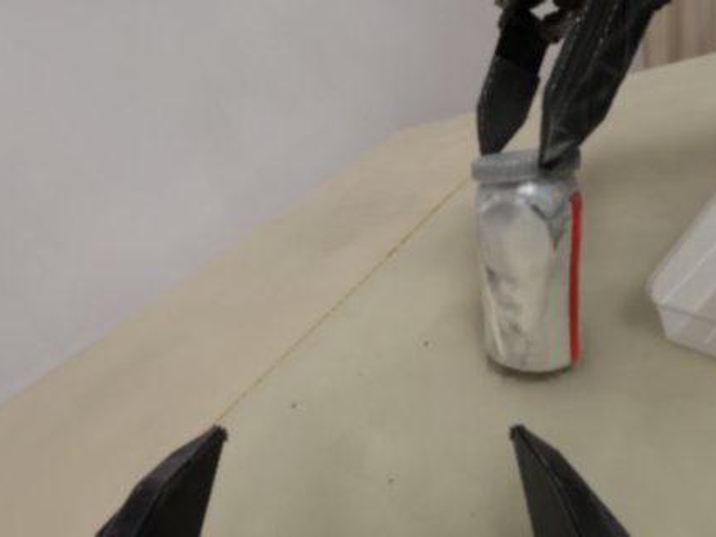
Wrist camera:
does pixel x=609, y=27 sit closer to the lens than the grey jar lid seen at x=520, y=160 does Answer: Yes.
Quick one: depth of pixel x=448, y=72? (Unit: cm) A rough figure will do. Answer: Approx. 112 centimetres.
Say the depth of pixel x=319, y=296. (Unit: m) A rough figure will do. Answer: Approx. 0.41 metres.
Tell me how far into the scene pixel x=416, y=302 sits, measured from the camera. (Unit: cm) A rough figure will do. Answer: Approx. 32 centimetres.
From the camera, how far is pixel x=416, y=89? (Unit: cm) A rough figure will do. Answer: Approx. 104 centimetres.
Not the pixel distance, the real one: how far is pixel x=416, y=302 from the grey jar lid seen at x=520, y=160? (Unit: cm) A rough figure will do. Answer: Approx. 18 centimetres.
